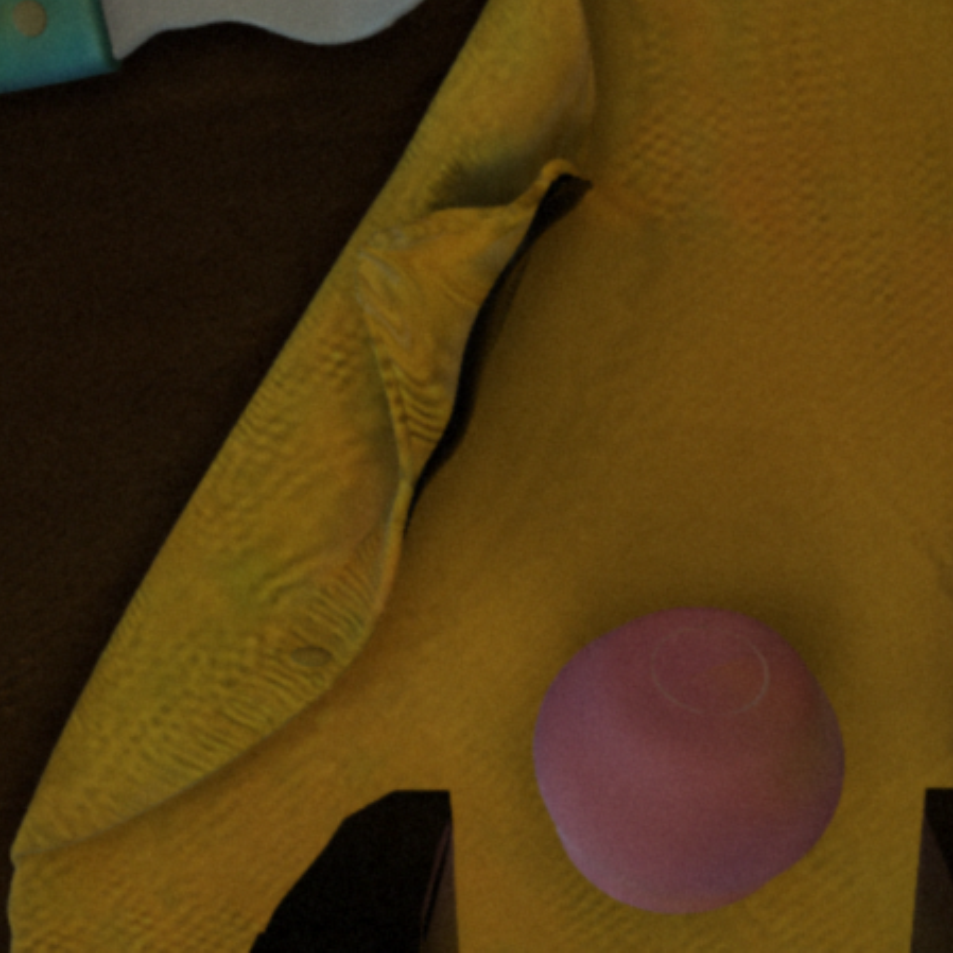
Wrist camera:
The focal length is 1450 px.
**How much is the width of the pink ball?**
4.0 cm

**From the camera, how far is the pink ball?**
18.5 cm

